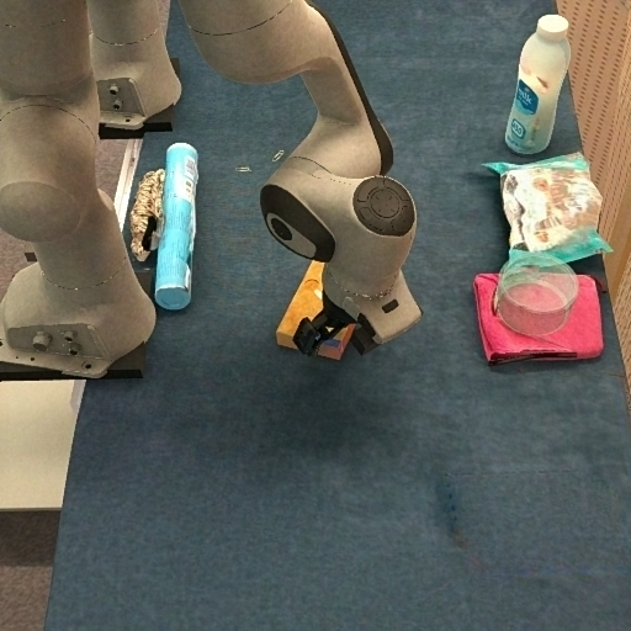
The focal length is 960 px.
[INFO] distance from pixel <383, 337> to the blue cylinder seen at <169, 258>: 0.39 metres.
[INFO] depth at the clear plastic jar seen at <533, 325>: 1.28 metres.
[INFO] more distant of pixel <291, 205> / pixel <577, 303>: Pixel <577, 303>.
[INFO] camera proximity pixel <30, 503> vs the blue cylinder seen at <169, 258>: The blue cylinder seen at <169, 258>.
[INFO] which farther pixel <383, 337> vs pixel <544, 221>: Pixel <544, 221>.
